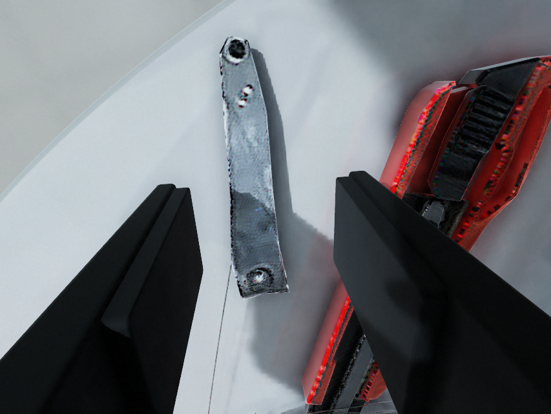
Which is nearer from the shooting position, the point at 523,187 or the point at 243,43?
the point at 243,43

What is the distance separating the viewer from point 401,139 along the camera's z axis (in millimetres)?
101

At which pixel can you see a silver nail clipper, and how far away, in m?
(256, 218), 0.098 m

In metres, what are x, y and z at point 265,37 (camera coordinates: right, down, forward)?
(-0.003, -0.048, 0.093)

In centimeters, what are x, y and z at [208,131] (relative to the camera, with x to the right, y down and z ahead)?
(-2.1, -2.3, 10.0)

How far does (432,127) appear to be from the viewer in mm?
93

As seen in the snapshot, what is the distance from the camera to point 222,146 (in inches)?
4.03

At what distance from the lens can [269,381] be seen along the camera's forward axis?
5.44 inches

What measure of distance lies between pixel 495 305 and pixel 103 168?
0.105 metres

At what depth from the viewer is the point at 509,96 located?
3.58 inches

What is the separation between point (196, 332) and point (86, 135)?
8.0 cm

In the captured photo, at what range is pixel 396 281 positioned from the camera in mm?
43

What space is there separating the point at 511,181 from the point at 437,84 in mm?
40

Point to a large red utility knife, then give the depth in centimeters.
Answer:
(484, 154), 9.4 centimeters

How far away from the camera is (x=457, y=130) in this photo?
91 mm

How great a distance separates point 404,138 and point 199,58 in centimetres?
6.5

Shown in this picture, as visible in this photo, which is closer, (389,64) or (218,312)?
(389,64)

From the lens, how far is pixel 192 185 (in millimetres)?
106

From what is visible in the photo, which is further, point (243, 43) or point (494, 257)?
point (494, 257)
